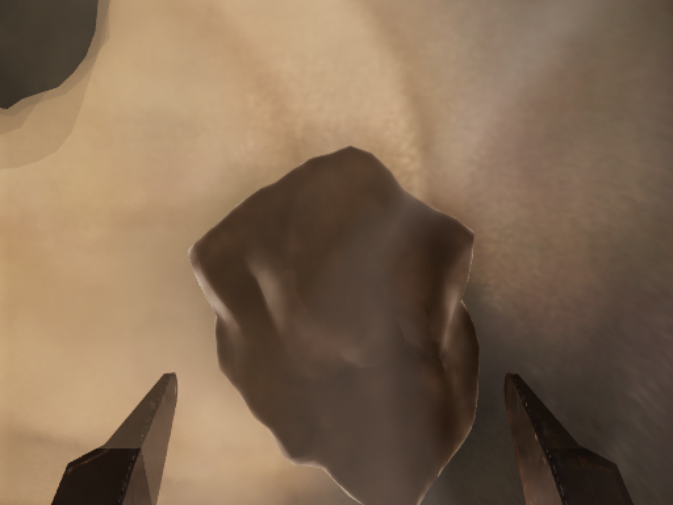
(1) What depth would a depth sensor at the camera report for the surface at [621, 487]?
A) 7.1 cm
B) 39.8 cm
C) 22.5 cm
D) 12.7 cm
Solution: D) 12.7 cm
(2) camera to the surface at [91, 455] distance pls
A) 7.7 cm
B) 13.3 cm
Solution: B) 13.3 cm
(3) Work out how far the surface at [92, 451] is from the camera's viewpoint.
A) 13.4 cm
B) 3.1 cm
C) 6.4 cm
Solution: A) 13.4 cm
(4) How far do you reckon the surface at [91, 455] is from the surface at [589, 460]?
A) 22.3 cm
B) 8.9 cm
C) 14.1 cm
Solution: B) 8.9 cm
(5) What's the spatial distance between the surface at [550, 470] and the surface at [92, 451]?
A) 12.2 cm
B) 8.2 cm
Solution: B) 8.2 cm
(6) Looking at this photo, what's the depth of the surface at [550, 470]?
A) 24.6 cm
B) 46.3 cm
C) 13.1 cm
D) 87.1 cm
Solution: C) 13.1 cm
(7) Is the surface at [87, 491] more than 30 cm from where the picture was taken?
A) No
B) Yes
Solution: A) No
